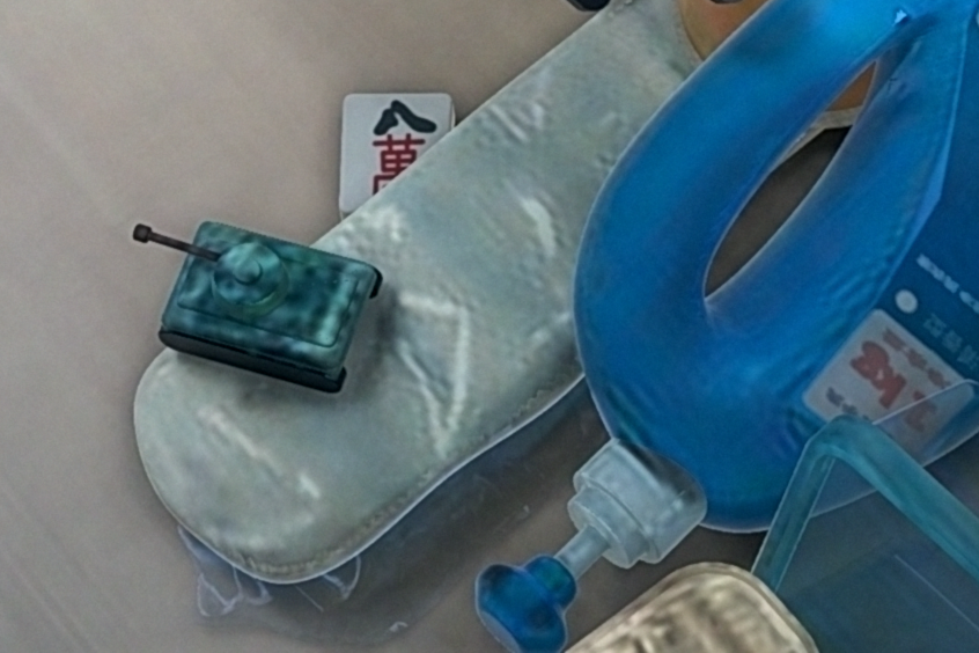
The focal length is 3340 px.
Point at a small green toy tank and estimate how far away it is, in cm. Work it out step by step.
Location: (287, 317)
Endpoints: (228, 365), (263, 235)
Size in the image = sqrt((263 - 228)**2 + (365 - 235)**2) = 135 px
True size ~ 3.9 cm
Depth = focal length * true size / size in the image = 3340 * 3.9 / 135 = 96.5 cm
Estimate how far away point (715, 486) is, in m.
0.913
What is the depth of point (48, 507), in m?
0.974
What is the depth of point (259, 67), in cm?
104.9
